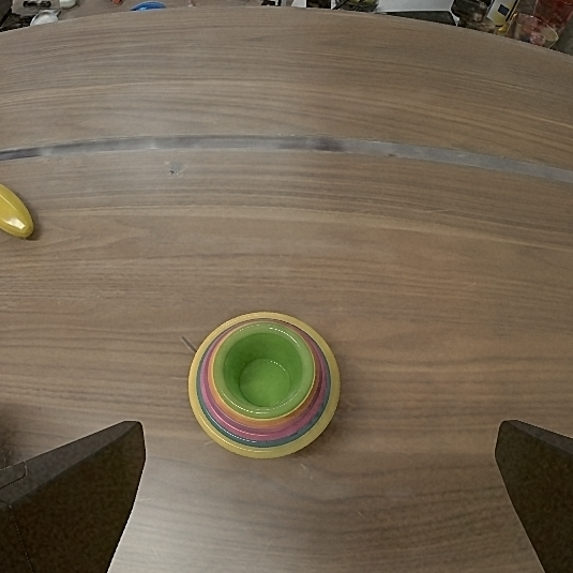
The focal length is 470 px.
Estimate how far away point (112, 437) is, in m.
0.091
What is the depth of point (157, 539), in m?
0.275
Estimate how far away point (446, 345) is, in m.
0.327
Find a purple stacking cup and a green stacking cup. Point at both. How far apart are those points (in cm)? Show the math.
Purple stacking cup: at (252, 428), depth ≈ 24.0 cm
Green stacking cup: at (270, 383), depth ≈ 26.4 cm
Difference across the image ≈ 2.3 cm
Depth difference = 26.4 − 24.0 = 2.4 cm
Total distance = √(difference across the image² + depth difference²) = √(2.3² + 2.4²) = 3.3 cm
